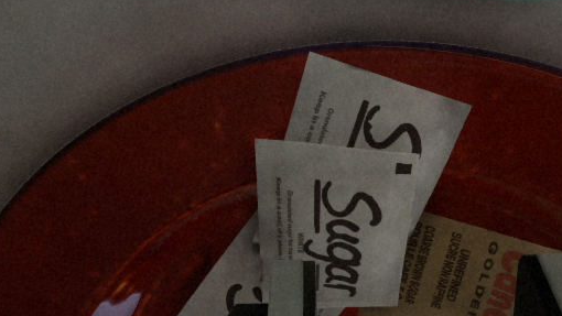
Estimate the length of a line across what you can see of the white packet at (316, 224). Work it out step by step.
True size ≈ 4.0 cm
Edges: (259, 219), (407, 234)
Apparent size = √((407 − 259)² + (234 − 219)²) = 149 px
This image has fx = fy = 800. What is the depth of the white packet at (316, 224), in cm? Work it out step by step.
Distance from the camera = focal length × true size ÷ apparent size = 800 × 4.0 ÷ 149 = 21.5 cm
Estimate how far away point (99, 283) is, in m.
0.223
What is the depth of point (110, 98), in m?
0.217
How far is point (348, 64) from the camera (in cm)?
18.8
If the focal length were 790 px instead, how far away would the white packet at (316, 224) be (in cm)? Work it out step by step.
Distance from the camera = focal length × true size ÷ apparent size = 790 × 4.0 ÷ 149 = 21.2 cm
